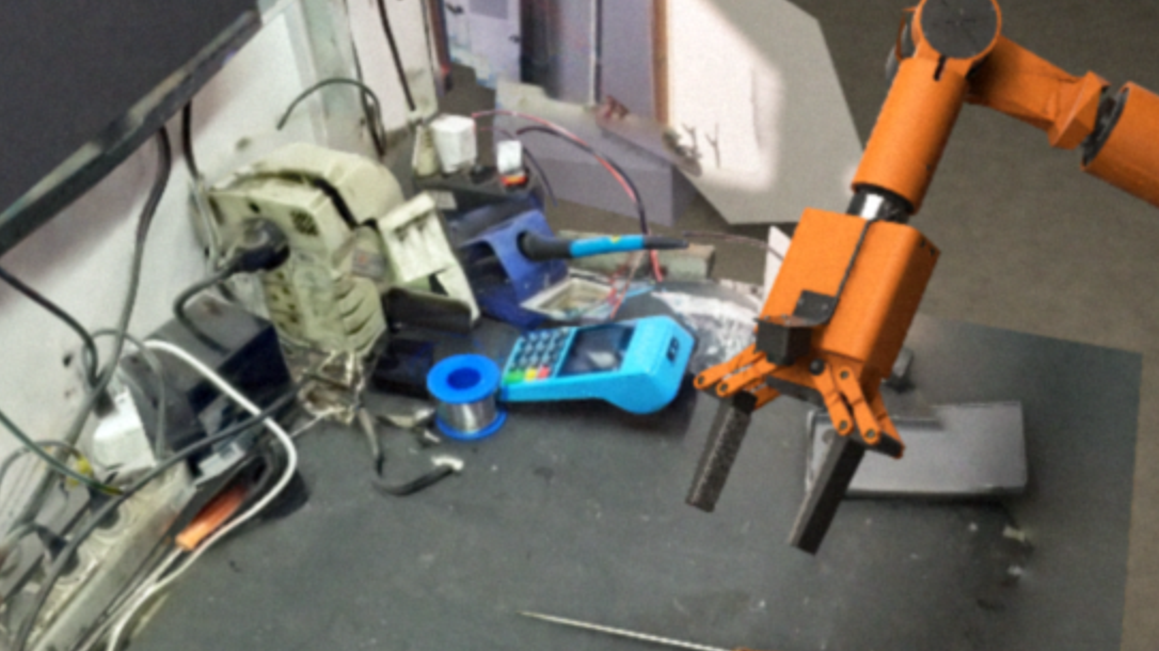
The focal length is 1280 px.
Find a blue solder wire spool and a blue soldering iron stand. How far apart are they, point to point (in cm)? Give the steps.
Blue solder wire spool: at (470, 419), depth ≈ 104.3 cm
Blue soldering iron stand: at (509, 284), depth ≈ 114.1 cm
Difference in the image plane ≈ 12.4 cm
Depth difference = 114.1 - 104.3 = 9.8 cm
Distance = sqrt(difference in the image plane^2 + depth difference^2) = sqrt(12.4^2 + 9.8^2) = 15.8 cm
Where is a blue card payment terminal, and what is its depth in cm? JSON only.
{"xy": [649, 376], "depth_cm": 101.2}
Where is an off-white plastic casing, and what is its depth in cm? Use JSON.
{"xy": [427, 233], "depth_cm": 110.9}
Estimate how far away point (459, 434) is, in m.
1.046
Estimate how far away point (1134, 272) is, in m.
2.429
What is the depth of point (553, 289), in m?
1.144
